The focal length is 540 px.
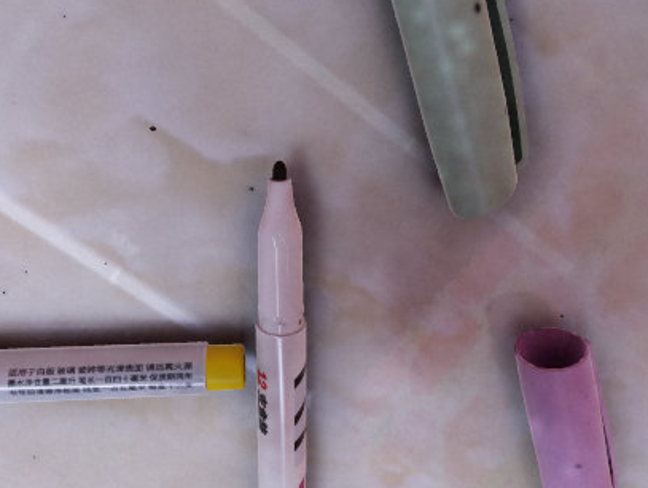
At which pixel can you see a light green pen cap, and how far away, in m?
(483, 98), 0.084 m

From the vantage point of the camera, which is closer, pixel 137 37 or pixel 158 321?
pixel 137 37

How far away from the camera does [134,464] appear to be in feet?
0.41

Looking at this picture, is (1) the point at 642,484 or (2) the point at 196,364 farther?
(1) the point at 642,484

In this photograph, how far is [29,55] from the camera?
85 mm

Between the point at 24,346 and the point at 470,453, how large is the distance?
0.335ft

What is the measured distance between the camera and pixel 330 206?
4.10 inches

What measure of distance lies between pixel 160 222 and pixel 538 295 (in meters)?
0.08

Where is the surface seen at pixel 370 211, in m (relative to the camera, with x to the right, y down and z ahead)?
(0.008, -0.007, 0.105)

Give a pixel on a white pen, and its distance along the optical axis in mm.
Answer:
(282, 249), 96 mm

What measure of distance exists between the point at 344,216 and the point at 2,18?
71 millimetres

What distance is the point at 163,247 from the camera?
0.10 m

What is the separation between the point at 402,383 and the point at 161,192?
66 mm

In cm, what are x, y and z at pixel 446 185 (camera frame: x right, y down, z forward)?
(2.0, -1.1, 9.5)

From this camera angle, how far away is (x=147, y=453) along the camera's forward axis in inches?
4.91

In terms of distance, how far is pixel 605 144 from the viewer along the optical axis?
0.345 feet

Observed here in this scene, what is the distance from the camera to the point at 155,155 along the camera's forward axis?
9.6cm

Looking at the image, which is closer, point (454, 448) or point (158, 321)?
point (158, 321)

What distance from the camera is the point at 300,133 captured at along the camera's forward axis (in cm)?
9.7
